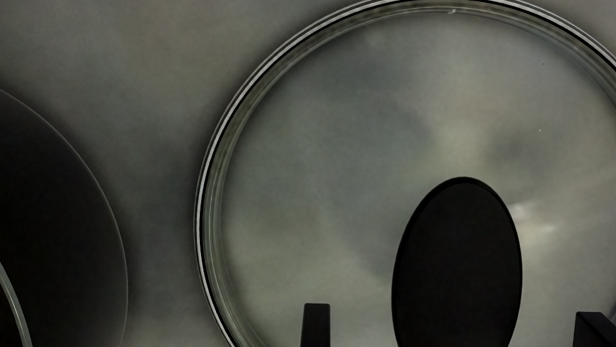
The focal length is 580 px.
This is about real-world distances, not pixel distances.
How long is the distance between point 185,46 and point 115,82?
2.9 centimetres

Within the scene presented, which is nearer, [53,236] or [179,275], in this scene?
[53,236]

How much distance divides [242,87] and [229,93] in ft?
0.053

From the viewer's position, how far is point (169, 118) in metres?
0.217

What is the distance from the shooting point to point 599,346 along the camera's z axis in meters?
0.139

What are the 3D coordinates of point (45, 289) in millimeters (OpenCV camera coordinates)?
(-71, 31, 162)

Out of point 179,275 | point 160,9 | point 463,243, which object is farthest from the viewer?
point 179,275

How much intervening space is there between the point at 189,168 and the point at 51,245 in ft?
0.205

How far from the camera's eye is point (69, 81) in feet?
0.710

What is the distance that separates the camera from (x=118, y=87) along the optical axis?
0.707 ft

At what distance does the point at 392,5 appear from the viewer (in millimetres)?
189

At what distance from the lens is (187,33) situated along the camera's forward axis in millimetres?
210

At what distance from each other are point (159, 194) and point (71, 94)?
1.93 inches

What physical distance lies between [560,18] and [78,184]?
0.168 metres

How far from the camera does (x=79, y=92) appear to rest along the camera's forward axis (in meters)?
0.217

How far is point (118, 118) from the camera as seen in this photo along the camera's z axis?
218mm

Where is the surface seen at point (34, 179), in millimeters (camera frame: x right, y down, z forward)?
(-82, 2, 177)

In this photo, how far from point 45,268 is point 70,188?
0.036 metres

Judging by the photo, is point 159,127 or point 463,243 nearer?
point 463,243

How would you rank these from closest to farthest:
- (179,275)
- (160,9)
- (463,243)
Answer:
(463,243), (160,9), (179,275)

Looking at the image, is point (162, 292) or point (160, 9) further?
point (162, 292)

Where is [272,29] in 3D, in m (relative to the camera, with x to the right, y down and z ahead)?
(-0.013, -0.051, 0.207)

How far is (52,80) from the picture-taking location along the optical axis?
21.7 centimetres
